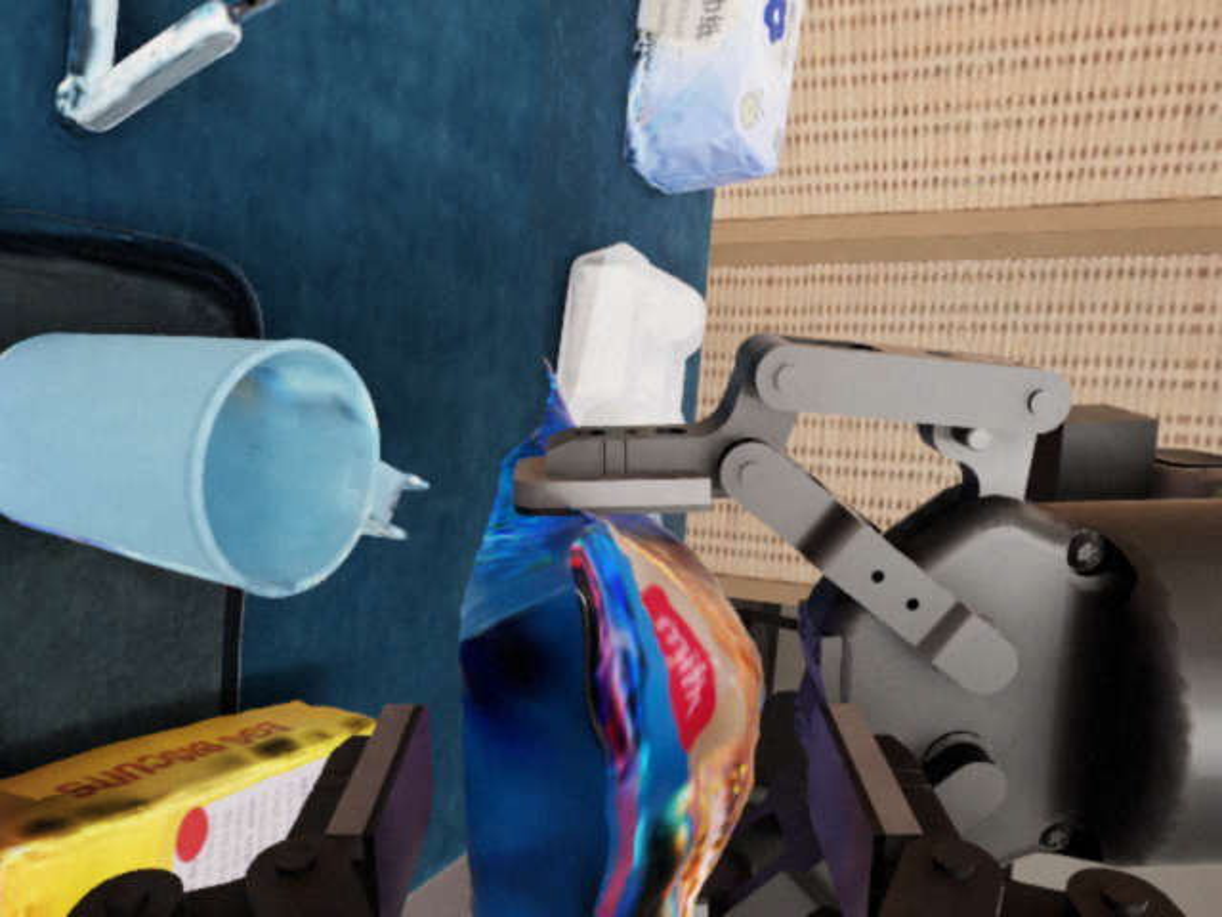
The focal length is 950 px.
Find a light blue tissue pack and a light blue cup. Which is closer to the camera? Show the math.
Light blue tissue pack: at (686, 60), depth ≈ 67.4 cm
Light blue cup: at (277, 507), depth ≈ 31.9 cm
Depths: 31.9 < 67.4
Closer: light blue cup
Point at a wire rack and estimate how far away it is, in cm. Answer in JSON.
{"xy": [136, 85], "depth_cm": 30.1}
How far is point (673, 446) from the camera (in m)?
0.180
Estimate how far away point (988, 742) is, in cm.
19.2
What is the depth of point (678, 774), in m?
0.135
